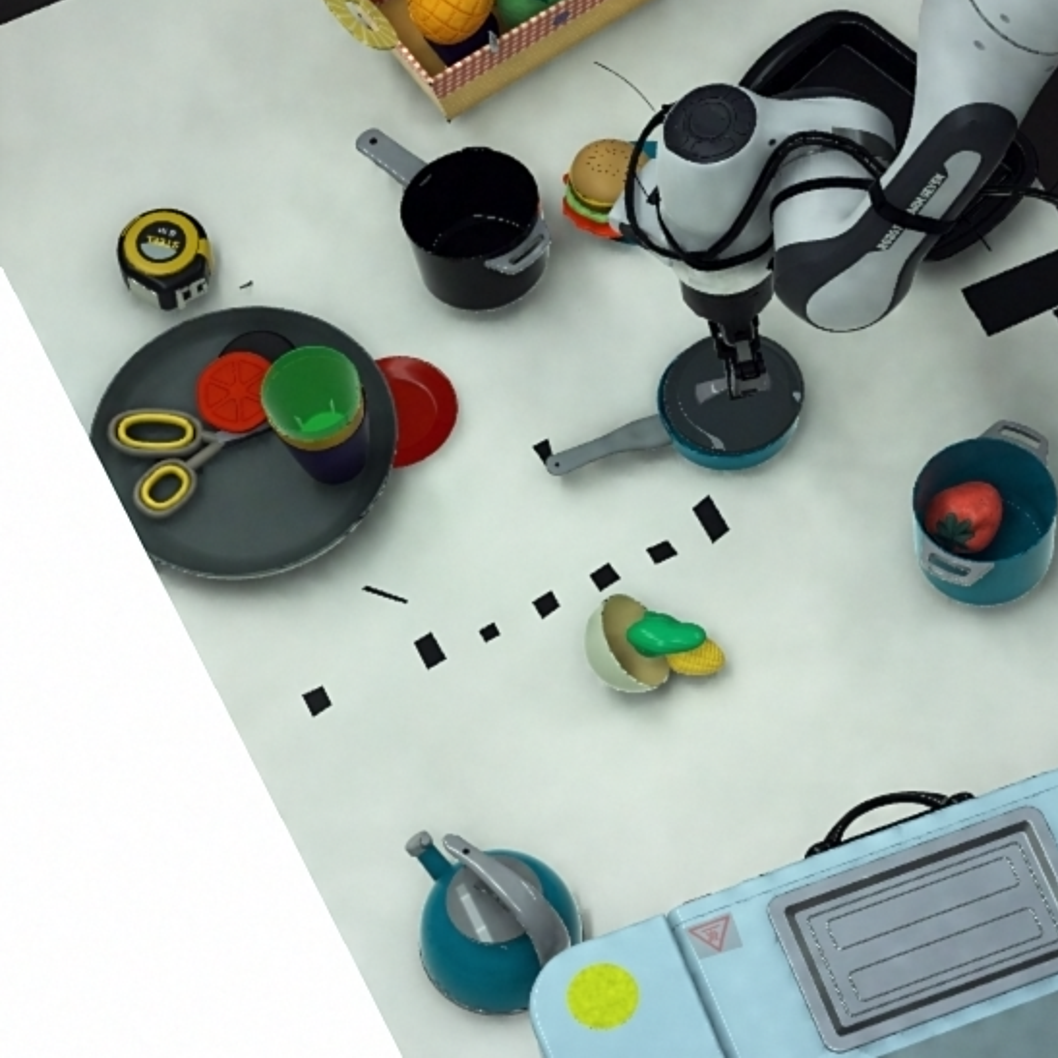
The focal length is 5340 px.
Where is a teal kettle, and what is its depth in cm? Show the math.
Position in the image: (548, 915)
Edges: (488, 849), (512, 1015)
Size in pixels = sqrt((512 - 488)^2 + (1015 - 849)^2) = 168 px
Actual size: about 12.6 cm
Depth = focal length * actual size / size in pixels = 5340 * 12.6 / 168 = 400.5 cm
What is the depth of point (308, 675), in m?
4.181
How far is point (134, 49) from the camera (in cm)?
448.5
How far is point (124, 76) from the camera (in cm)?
447.2
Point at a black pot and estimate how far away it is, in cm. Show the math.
Position in the image: (482, 231)
Edges: (405, 233), (530, 172)
Size in pixels = sqrt((530 - 405)^2 + (233 - 172)^2) = 139 px
Actual size: about 11.3 cm
Depth = focal length * actual size / size in pixels = 5340 * 11.3 / 139 = 434.1 cm
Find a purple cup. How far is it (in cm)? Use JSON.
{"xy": [345, 453], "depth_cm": 419.6}
